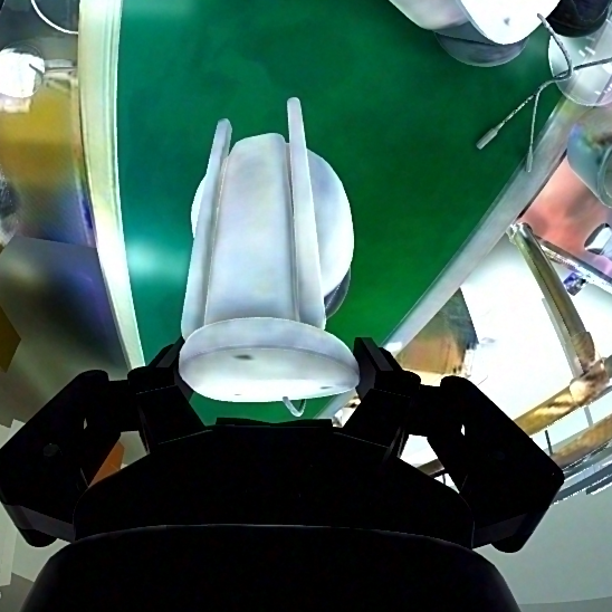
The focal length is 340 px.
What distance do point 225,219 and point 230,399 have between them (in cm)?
8.4

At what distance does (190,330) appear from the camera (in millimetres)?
112

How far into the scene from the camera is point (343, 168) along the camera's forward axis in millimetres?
327

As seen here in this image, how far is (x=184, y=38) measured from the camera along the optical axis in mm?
216

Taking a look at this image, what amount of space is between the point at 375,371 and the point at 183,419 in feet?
0.23

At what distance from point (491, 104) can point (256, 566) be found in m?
0.37

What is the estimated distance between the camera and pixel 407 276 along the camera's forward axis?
0.45 meters

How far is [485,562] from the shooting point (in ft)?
0.09

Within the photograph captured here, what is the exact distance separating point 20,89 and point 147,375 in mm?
493

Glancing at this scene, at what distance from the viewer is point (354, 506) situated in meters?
0.06

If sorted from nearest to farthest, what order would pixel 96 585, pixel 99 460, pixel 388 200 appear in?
pixel 96 585 < pixel 99 460 < pixel 388 200

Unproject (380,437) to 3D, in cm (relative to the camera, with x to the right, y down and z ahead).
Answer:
(1.7, 2.9, 7.0)

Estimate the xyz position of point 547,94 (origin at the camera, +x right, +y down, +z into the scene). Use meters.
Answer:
(0.249, -0.213, 0.236)

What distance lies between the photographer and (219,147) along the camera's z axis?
0.532 ft

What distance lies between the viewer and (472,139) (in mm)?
291

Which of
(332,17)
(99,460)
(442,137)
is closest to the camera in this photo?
(99,460)

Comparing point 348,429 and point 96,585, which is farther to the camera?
point 348,429

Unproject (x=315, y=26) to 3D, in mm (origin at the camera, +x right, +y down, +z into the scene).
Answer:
(11, -232, 215)

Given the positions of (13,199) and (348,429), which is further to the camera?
(13,199)

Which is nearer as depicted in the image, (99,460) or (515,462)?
(515,462)

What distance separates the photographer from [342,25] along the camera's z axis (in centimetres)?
21.4

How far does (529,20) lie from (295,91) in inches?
8.22

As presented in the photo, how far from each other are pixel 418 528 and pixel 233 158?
16.3 cm
